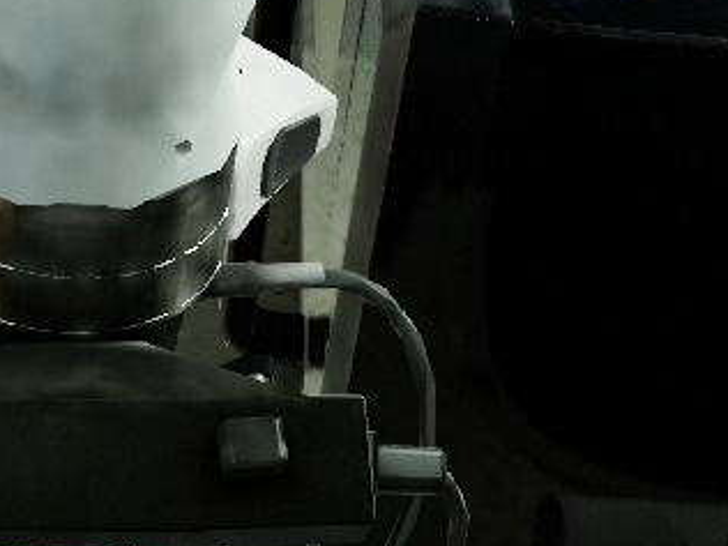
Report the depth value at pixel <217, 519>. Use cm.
The image puts pixel <217, 519> at a depth of 46.9 cm.
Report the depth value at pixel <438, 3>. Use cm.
The image puts pixel <438, 3> at a depth of 59.2 cm.
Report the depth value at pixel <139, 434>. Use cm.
The image puts pixel <139, 434> at a depth of 47.4 cm.
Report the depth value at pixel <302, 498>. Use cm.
The image puts pixel <302, 498> at a depth of 47.6 cm.
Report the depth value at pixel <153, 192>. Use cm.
The image puts pixel <153, 192> at a depth of 47.0 cm.
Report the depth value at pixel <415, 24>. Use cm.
The image puts pixel <415, 24> at a depth of 58.9 cm.
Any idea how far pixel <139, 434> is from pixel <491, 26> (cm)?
The distance separating pixel <139, 434> and pixel <491, 26> is roughly 19.2 cm.
